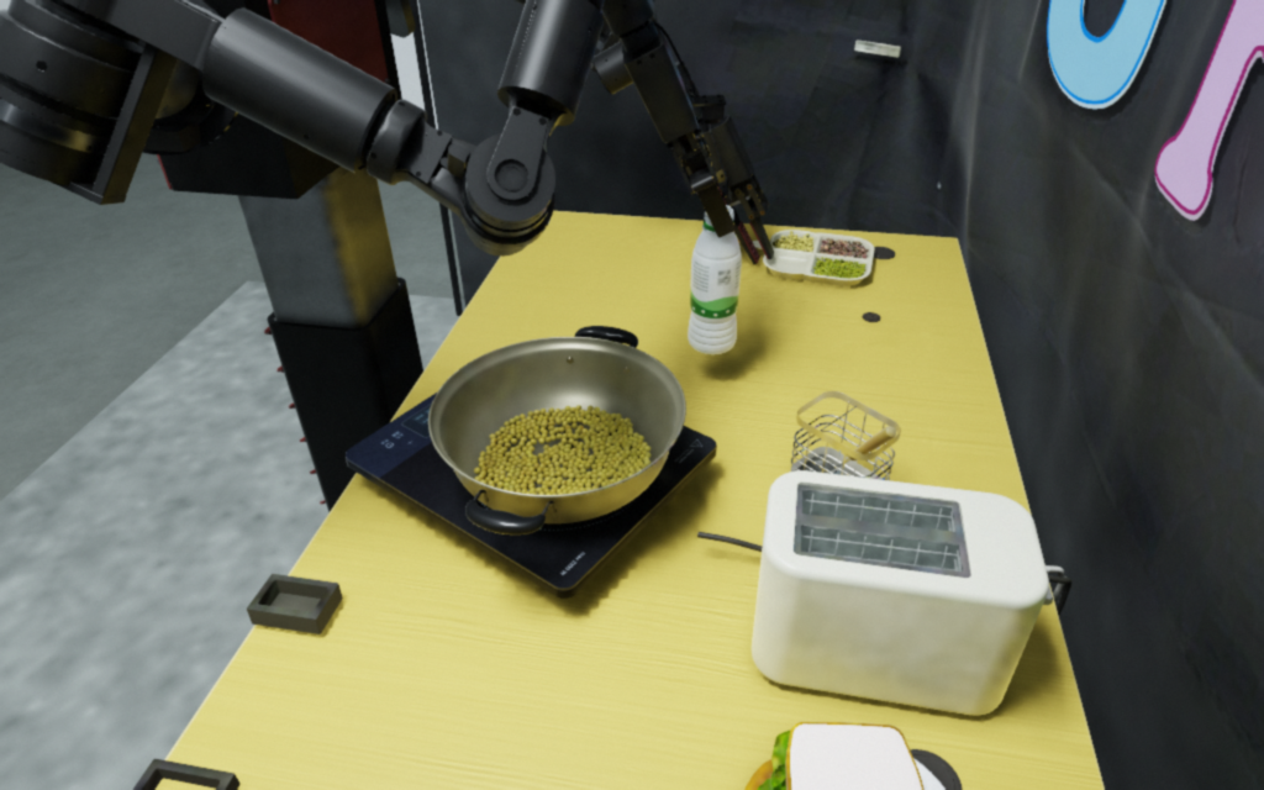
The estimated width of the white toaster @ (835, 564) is 21.2 cm.
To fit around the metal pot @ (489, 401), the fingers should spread 26.2 cm.
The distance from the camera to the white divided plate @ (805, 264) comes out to 137.6 cm.
